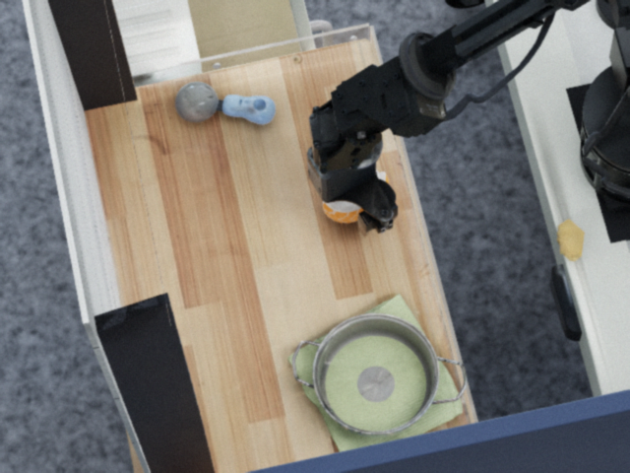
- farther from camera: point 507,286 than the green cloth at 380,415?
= yes
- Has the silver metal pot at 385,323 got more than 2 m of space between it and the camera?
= no
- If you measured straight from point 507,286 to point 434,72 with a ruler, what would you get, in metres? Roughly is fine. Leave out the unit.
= 0.8
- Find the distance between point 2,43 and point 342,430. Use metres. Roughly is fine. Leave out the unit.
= 0.9
